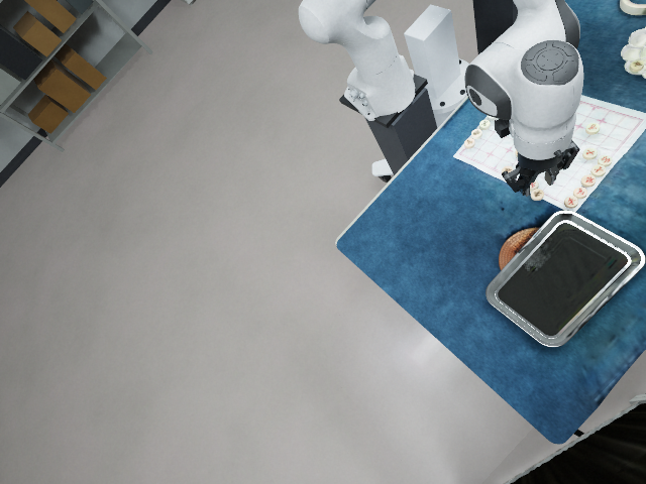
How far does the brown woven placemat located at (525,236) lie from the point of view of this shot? Approx. 79.8 centimeters
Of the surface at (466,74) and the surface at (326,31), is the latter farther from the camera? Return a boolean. True
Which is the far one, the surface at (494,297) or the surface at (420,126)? The surface at (420,126)
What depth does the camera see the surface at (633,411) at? Approx. 105.8 centimeters
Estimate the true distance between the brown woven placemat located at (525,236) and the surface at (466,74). Approx. 37.0 centimeters
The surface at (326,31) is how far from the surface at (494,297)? Approx. 65.0 centimeters
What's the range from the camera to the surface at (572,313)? Approx. 71.1 centimeters
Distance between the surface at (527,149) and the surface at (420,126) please Approx. 55.4 centimeters
